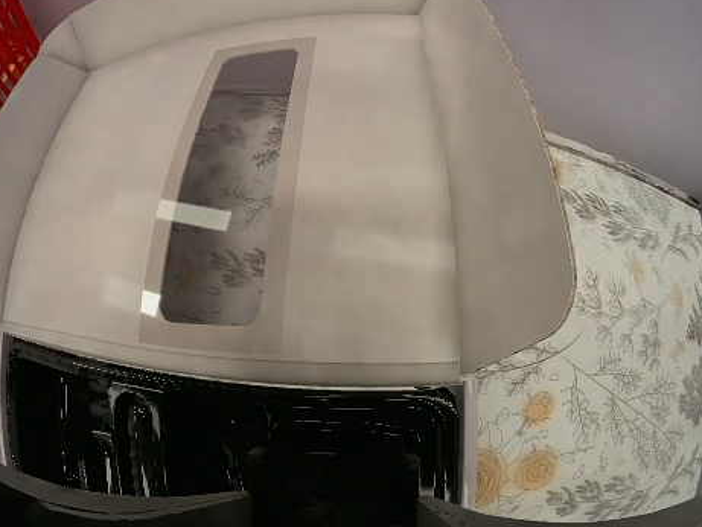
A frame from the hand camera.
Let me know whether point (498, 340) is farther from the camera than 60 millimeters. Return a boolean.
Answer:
true
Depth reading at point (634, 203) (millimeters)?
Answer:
186
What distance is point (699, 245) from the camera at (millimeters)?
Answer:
171
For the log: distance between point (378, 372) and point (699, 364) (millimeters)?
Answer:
286
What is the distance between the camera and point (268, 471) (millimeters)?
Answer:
74
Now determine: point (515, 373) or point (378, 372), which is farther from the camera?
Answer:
point (515, 373)
